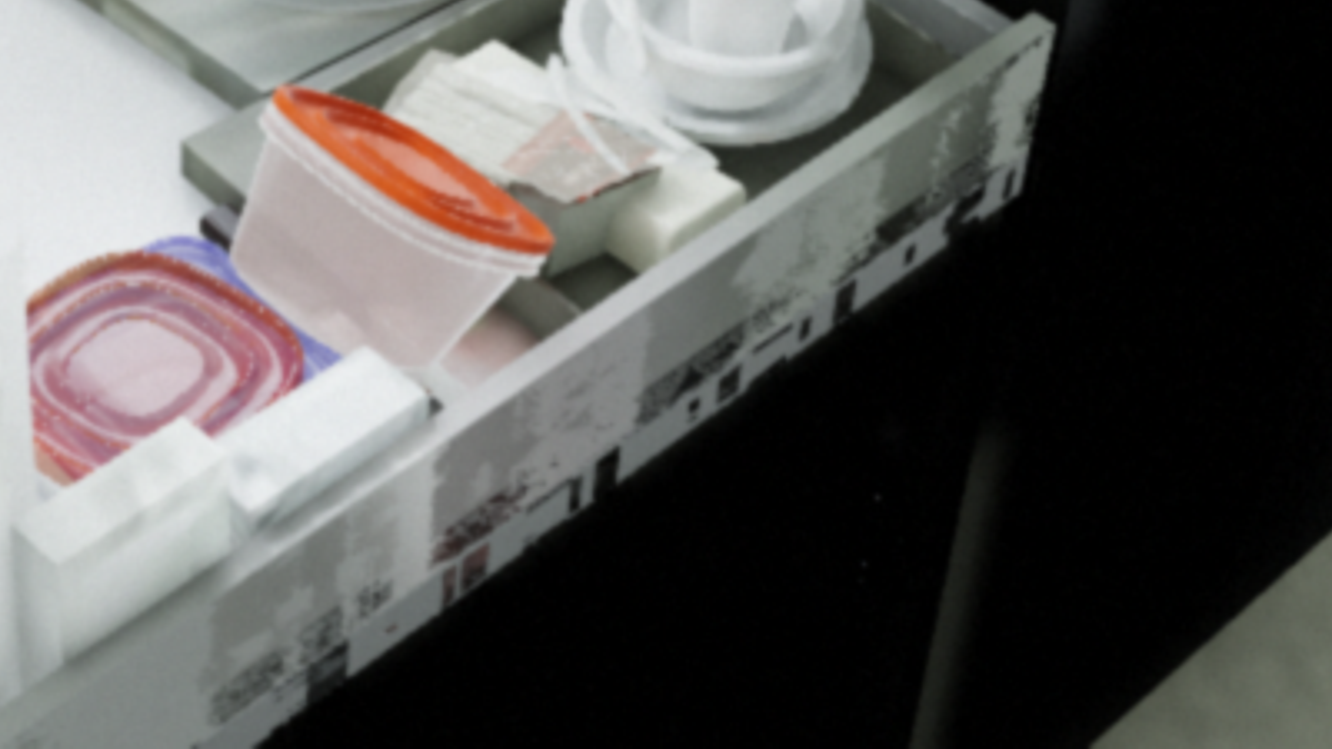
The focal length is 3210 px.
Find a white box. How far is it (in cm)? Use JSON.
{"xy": [114, 540], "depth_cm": 149.6}
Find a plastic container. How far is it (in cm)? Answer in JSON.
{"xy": [318, 208], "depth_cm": 169.1}
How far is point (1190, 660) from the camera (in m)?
2.902
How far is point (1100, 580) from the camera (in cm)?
258.2
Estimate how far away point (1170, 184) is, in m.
2.247
